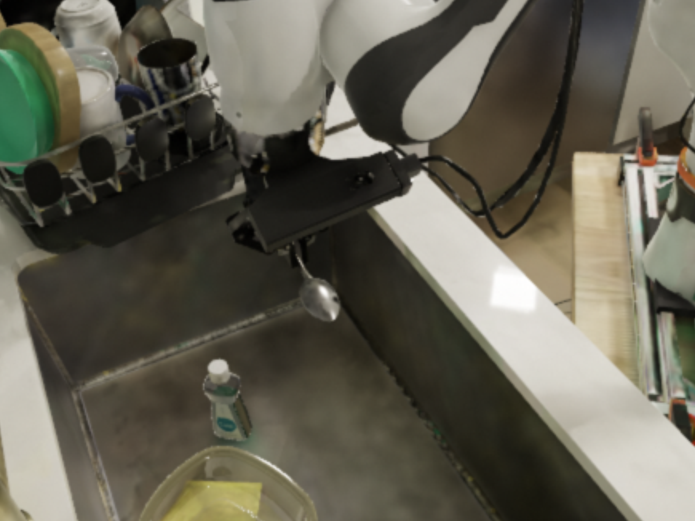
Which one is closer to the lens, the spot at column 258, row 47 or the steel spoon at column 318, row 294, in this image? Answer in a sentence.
Weighing the spot at column 258, row 47 against the steel spoon at column 318, row 294 for camera distance, the nearer is the spot at column 258, row 47.
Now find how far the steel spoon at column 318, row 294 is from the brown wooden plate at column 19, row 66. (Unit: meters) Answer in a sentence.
Measured point to point, the brown wooden plate at column 19, row 66 and the steel spoon at column 318, row 294 are 0.378m apart.
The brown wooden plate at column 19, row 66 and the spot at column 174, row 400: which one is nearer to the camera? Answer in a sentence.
The nearer to the camera, of the brown wooden plate at column 19, row 66 and the spot at column 174, row 400, is the brown wooden plate at column 19, row 66.
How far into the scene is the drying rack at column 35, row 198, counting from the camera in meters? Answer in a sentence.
The distance from the camera to the drying rack at column 35, row 198 is 0.775m.
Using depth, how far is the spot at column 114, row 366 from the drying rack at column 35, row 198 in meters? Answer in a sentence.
In the real scene, the spot at column 114, row 366 and the drying rack at column 35, row 198 are separated by 0.329m, point to point.
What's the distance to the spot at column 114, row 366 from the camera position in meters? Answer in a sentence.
The picture puts the spot at column 114, row 366 at a depth of 1.030m.
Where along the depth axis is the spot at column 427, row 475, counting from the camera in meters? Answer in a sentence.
The distance from the camera to the spot at column 427, row 475 is 0.906m.
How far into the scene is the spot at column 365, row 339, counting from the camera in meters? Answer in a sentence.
The depth of the spot at column 365, row 339 is 1.064m.
